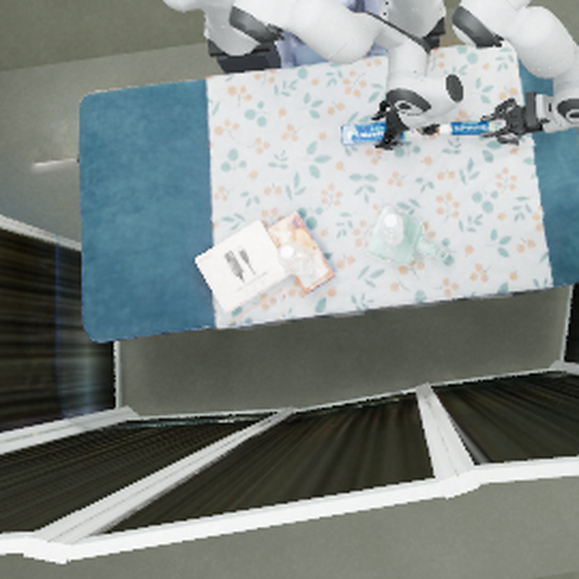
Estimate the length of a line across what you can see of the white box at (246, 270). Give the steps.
Real size ≈ 16.5 cm
Edge pixels: (227, 240), (260, 293)
Apparent size = √((260 − 227)² + (293 − 240)²) = 62 px
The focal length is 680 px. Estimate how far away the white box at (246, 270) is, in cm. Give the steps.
Depth = focal length × real size ÷ apparent size = 680 × 16.5 ÷ 62 = 181.0 cm
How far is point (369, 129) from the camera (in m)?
1.847
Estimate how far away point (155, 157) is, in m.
1.885
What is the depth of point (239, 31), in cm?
136.1
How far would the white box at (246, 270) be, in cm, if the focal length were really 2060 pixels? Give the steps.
Depth = focal length × real size ÷ apparent size = 2060 × 16.5 ÷ 62 = 548.2 cm
